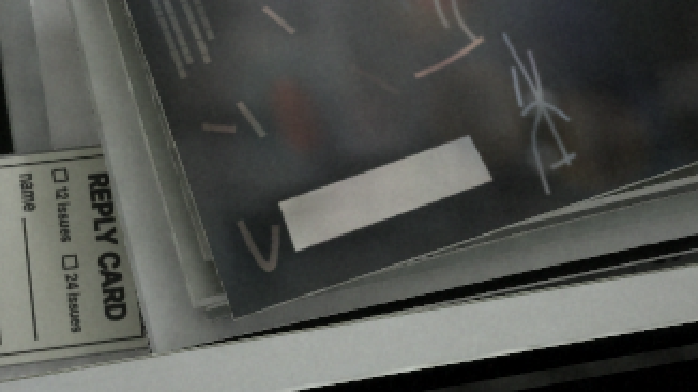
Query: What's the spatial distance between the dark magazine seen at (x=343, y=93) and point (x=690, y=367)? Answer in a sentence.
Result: Measured point to point, the dark magazine seen at (x=343, y=93) and point (x=690, y=367) are 17.7 centimeters apart.
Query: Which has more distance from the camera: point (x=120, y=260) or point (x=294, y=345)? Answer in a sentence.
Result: Measured from the camera, the farther of point (x=294, y=345) and point (x=120, y=260) is point (x=120, y=260).
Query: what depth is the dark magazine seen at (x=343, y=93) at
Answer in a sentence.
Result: The picture puts the dark magazine seen at (x=343, y=93) at a depth of 57.4 centimeters.
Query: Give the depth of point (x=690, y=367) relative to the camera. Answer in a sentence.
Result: The depth of point (x=690, y=367) is 55.8 centimeters.
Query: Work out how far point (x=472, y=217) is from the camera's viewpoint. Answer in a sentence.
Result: The depth of point (x=472, y=217) is 56.4 centimeters.
